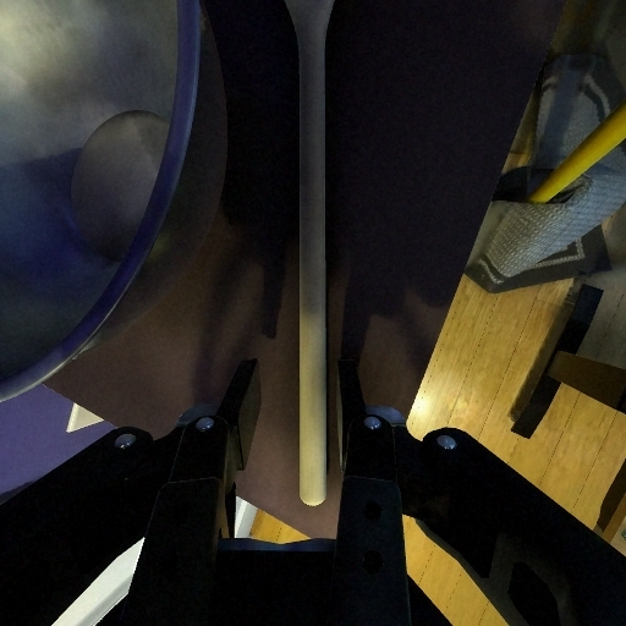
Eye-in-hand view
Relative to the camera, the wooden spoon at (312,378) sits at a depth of 13.9 cm.
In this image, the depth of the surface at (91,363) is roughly 18.9 cm.
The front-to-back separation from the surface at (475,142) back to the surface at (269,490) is 2.6 cm.
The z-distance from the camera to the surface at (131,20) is 15.5 cm.
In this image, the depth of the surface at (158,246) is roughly 9.6 cm.
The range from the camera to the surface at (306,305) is 13.9 cm.
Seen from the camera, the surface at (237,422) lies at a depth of 9.9 cm.
